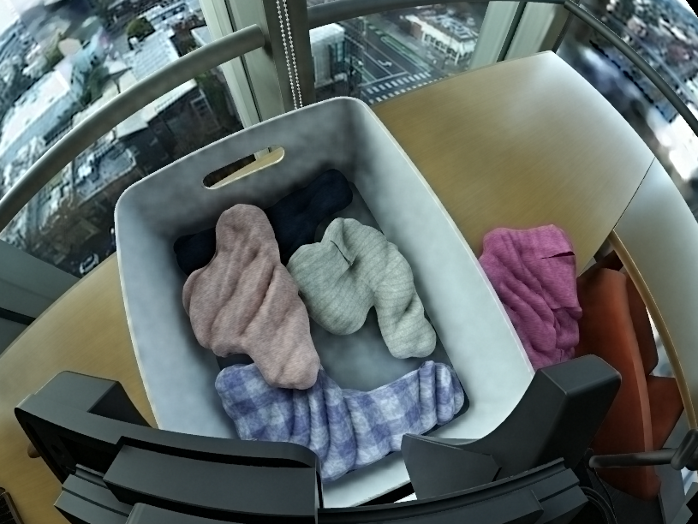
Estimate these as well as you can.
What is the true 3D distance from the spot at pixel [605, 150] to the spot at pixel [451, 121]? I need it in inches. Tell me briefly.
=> distance from the spot at pixel [605, 150] to the spot at pixel [451, 121] is roughly 16.7 inches
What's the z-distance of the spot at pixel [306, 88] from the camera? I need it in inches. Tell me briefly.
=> The spot at pixel [306, 88] has a depth from the camera of 17.2 inches.
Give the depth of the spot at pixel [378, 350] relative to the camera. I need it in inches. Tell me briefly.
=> From the lens, the spot at pixel [378, 350] is about 14.1 inches away.
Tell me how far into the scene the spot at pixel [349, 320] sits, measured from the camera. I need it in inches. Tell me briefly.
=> The spot at pixel [349, 320] is at a depth of 12.9 inches.
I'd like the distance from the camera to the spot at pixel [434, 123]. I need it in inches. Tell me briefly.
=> From where the picture was taken, the spot at pixel [434, 123] is about 19.4 inches away.
